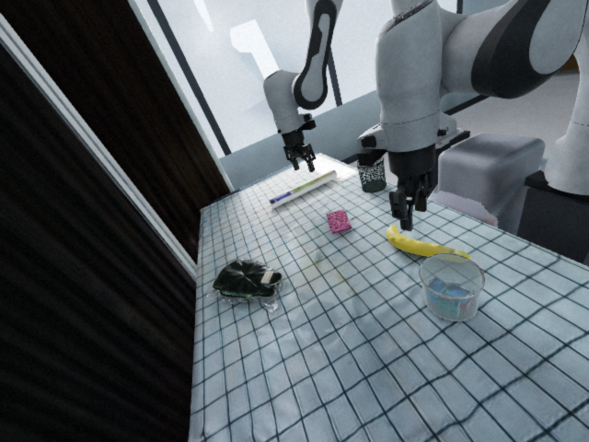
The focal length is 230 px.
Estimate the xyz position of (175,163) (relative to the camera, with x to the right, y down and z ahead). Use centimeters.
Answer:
(-60.4, -29.1, 118.1)

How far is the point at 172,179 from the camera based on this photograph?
121.0 centimetres

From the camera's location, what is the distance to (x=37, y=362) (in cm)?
42.7

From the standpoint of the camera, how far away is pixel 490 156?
2.291 ft

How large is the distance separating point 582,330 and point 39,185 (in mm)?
980

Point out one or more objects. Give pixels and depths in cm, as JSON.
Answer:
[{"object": "black gloves", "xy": [242, 280], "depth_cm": 62.4}, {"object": "black mesh pen holder", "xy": [368, 188], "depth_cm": 79.7}, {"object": "clear container", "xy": [435, 304], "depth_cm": 39.3}, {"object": "yellow banana", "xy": [425, 251], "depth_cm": 50.4}]

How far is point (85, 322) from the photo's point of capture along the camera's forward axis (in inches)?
20.11

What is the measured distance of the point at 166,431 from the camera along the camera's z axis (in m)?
0.631

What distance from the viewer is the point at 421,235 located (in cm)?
57.5

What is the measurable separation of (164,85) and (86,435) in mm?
1191

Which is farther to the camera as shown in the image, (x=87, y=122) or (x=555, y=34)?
(x=87, y=122)

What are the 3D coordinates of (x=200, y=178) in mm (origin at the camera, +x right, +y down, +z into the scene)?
(-506, -230, 1252)

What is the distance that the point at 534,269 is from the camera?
0.422m

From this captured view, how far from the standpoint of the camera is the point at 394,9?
0.708 m

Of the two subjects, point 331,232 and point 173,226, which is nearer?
point 331,232

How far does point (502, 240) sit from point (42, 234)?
3.104ft

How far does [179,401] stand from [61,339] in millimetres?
390

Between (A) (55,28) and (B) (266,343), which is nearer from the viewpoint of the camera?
(B) (266,343)
